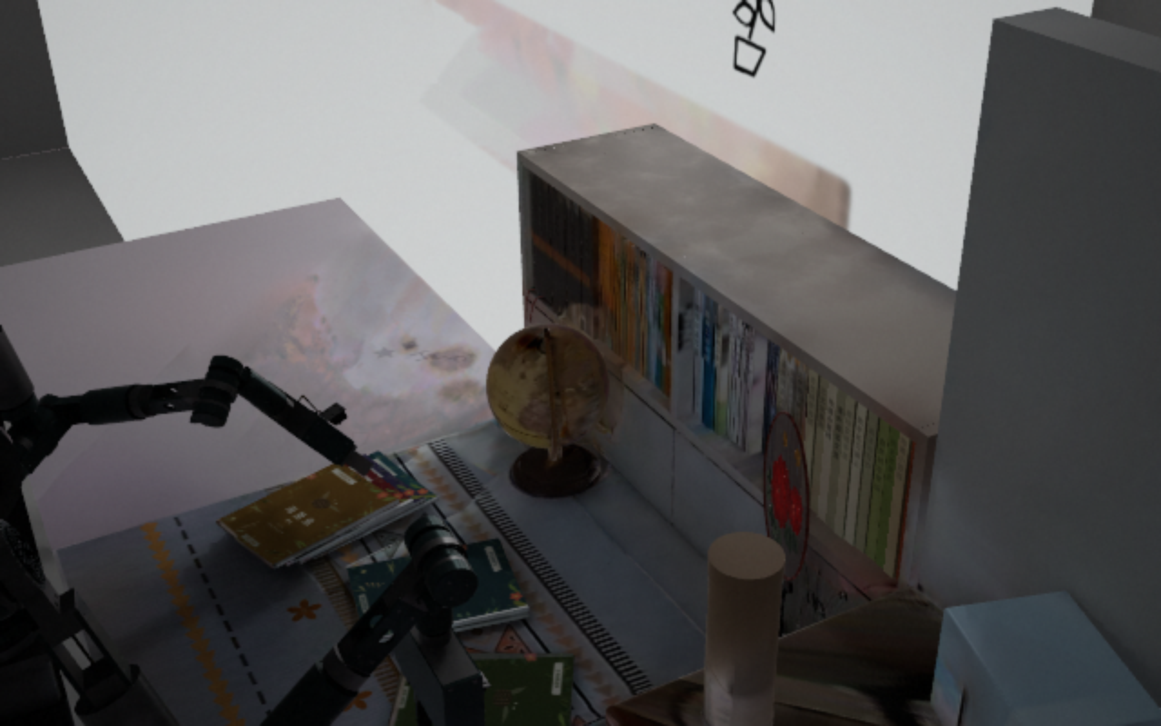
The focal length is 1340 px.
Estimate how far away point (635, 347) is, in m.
2.077
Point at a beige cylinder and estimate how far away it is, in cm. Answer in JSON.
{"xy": [751, 621], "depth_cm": 126.3}
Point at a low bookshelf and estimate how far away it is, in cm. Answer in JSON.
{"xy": [623, 418], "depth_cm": 213.8}
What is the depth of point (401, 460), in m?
2.243
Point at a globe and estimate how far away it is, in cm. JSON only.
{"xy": [546, 402], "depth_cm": 201.6}
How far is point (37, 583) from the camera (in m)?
1.155
